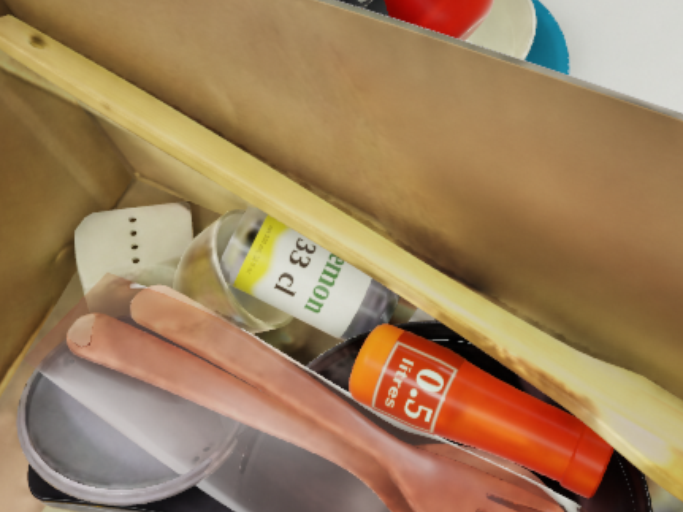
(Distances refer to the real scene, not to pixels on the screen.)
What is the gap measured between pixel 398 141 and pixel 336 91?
0.021 m

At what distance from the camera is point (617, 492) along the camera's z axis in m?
0.262

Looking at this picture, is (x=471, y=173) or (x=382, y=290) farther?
(x=382, y=290)

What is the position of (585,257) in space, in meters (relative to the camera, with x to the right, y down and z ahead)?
(0.062, 0.000, 0.228)

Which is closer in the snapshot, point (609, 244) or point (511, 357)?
point (609, 244)

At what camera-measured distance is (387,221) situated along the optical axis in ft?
0.879

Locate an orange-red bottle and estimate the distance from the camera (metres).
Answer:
(487, 424), 0.255 metres

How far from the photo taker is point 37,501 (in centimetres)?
30.7

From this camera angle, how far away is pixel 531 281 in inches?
10.16

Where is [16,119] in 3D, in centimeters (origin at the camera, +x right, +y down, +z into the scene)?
(-10.0, -4.2, 27.3)

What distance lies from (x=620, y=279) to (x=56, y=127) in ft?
0.601

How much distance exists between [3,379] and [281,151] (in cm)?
14.4

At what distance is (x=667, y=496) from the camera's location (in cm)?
28.5

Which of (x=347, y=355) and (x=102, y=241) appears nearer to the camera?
(x=347, y=355)

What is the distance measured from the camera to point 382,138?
222 millimetres

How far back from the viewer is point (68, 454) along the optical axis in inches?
10.65

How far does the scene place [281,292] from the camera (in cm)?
28.9

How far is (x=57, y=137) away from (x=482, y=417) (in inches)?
6.47
